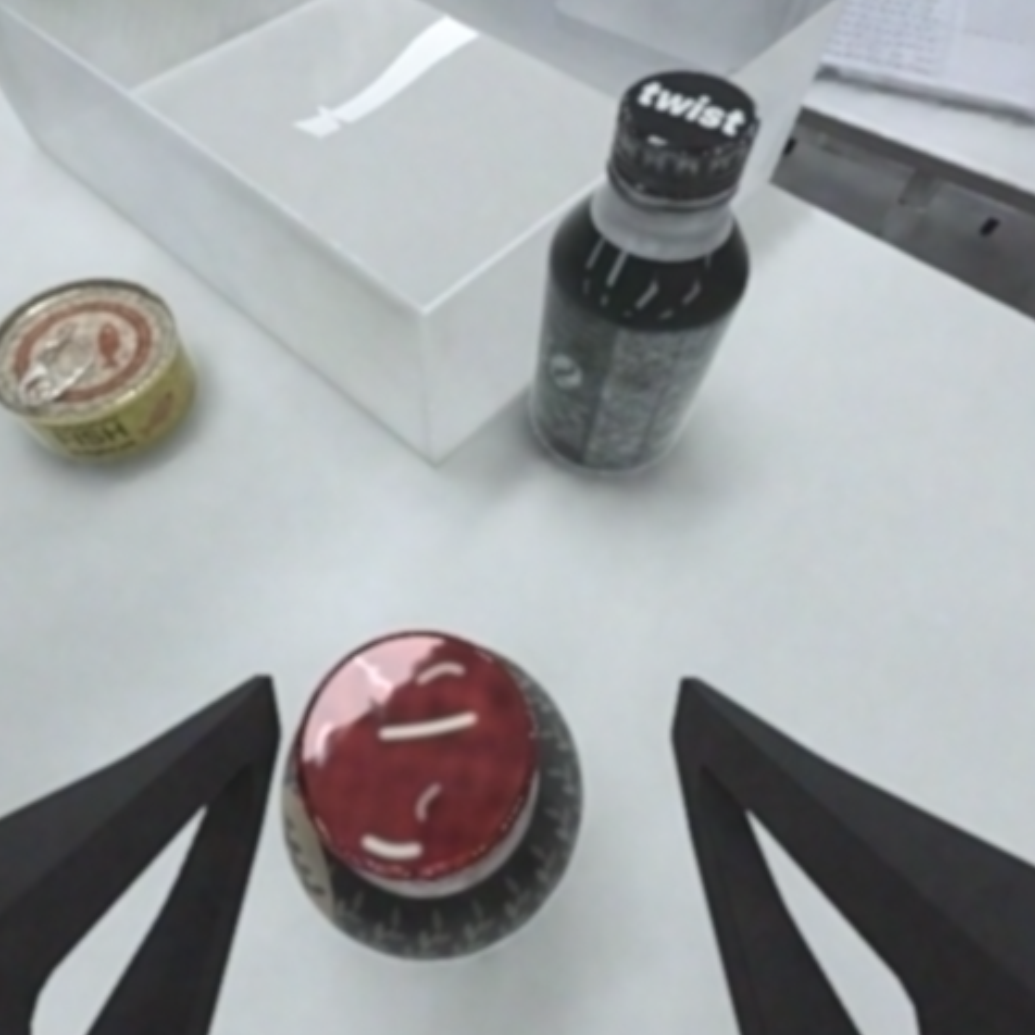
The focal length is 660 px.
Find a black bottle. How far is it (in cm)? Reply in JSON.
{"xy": [616, 264], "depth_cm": 19.4}
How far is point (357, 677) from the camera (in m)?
0.104
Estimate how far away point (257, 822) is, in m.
0.105
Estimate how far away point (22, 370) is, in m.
0.267
